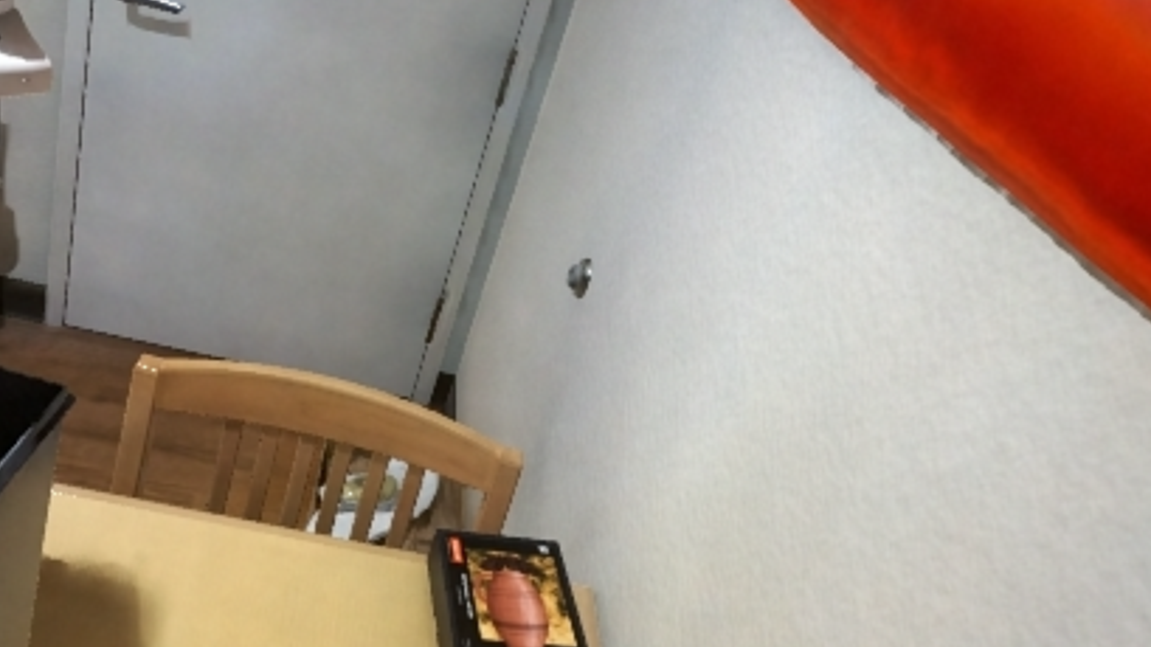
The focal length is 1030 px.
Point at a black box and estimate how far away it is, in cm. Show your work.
Pixel: (499, 625)
Endpoints: (436, 621), (579, 621)
Apparent size = 579 - 436 = 143 px
Actual size ~ 14.9 cm
Depth = focal length * actual size / apparent size = 1030 * 14.9 / 143 = 107.3 cm
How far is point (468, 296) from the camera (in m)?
2.636
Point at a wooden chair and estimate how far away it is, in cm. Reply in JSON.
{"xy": [471, 454], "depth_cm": 121.9}
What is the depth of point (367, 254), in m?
2.559
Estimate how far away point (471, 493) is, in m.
2.151
